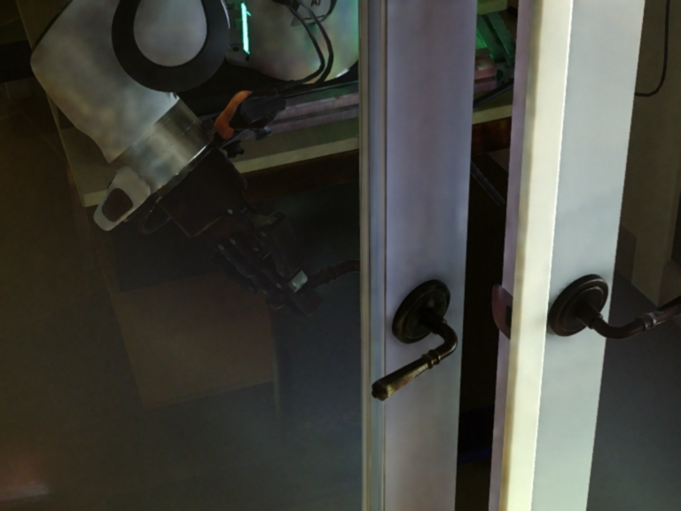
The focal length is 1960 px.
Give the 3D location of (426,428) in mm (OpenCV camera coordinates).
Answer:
(85, 172, 1951)

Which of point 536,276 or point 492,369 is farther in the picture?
point 492,369

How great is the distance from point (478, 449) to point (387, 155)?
4.013 feet

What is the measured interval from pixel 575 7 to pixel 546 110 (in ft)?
0.302

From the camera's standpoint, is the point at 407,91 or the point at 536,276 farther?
the point at 536,276

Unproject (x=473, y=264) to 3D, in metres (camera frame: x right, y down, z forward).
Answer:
(0.217, 0.015, 3.195)

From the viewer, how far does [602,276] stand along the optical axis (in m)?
1.825

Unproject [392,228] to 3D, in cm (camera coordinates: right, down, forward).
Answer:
(4.5, -2.4, 171.5)

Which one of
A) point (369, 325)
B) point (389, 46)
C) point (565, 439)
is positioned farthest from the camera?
point (565, 439)

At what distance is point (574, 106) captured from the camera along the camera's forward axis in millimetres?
1640

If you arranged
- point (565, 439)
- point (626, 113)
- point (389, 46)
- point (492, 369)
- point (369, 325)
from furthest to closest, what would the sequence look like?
point (492, 369), point (565, 439), point (369, 325), point (626, 113), point (389, 46)

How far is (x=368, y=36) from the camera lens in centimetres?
156.5

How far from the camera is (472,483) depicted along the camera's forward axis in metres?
2.870

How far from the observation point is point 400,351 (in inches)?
72.34

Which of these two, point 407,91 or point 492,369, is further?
point 492,369

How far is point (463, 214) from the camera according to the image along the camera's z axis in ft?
5.838

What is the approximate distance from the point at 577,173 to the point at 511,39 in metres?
0.685

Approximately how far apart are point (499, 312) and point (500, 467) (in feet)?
0.692

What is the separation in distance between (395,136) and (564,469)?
0.513m

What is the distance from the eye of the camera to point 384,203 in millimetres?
1690

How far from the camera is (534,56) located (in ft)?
5.117

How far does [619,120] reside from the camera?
169.1 cm

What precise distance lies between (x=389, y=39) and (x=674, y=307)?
1.400 ft
